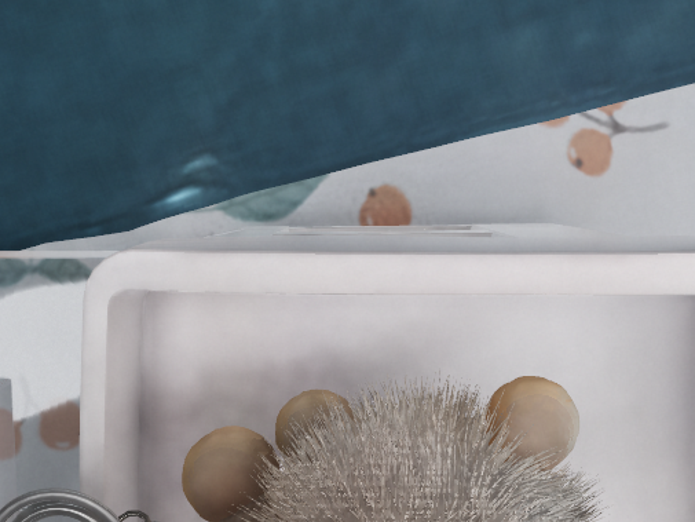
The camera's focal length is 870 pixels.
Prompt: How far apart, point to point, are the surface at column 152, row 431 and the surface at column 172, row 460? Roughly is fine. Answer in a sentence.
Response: The surface at column 172, row 460 lies at a distance from the surface at column 152, row 431 of about 1 centimetre.

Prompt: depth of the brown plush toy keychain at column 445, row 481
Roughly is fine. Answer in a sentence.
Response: Looking through the camera, the brown plush toy keychain at column 445, row 481 is about 13 centimetres away.

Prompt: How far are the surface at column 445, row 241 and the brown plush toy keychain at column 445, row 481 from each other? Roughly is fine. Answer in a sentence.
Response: The 3D distance between the surface at column 445, row 241 and the brown plush toy keychain at column 445, row 481 comes to 8 centimetres.

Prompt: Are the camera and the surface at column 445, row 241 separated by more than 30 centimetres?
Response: No.

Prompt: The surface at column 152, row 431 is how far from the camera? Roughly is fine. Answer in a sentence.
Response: Seen from the camera, the surface at column 152, row 431 lies at a depth of 22 centimetres.

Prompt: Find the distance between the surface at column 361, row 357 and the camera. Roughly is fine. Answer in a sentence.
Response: The camera is separated from the surface at column 361, row 357 by 21 centimetres.

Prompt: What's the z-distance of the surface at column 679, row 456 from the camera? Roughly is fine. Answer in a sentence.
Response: The depth of the surface at column 679, row 456 is 21 centimetres.

